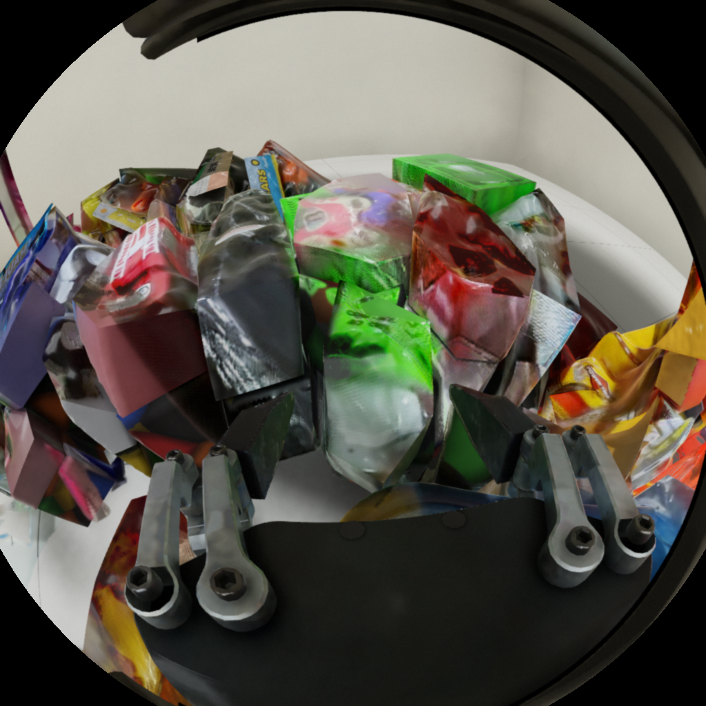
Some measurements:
Pixel column 69, row 329 is it farther from camera than pixel column 649, row 429?
(A) No
(B) Yes
(B) Yes
Pixel column 651, row 334 is it farther from camera than pixel column 158, row 520?
(A) Yes
(B) No
(A) Yes
Pixel column 70, row 336 is it farther from camera than pixel column 119, row 210?
(A) No
(B) Yes
(A) No
Pixel column 450, row 176 is it farther from camera than the dark red bag at column 461, row 267?
(A) No
(B) Yes
(B) Yes
